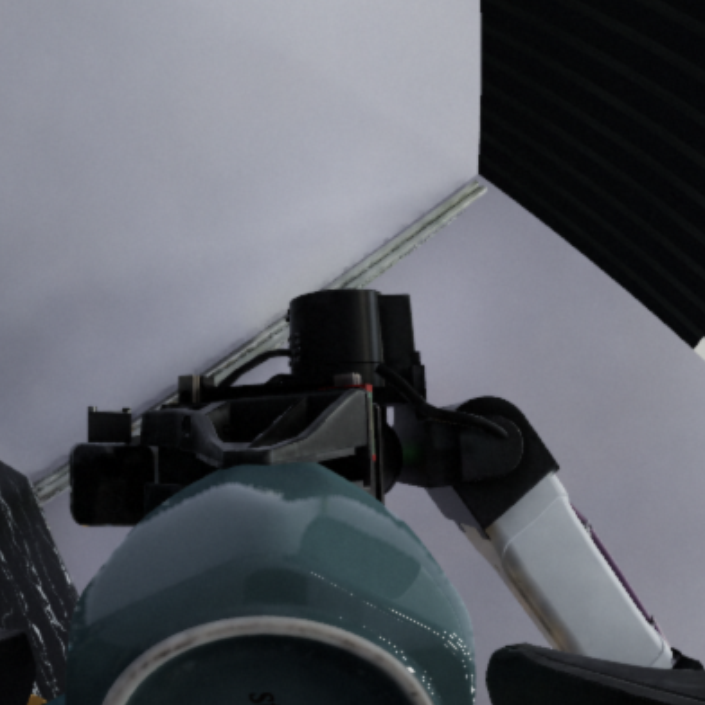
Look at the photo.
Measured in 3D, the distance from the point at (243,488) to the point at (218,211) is 0.658 m.
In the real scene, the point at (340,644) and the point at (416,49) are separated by 0.807 m, point to point.
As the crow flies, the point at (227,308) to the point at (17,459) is 0.419 m.
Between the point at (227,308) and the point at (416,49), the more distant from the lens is the point at (227,308).
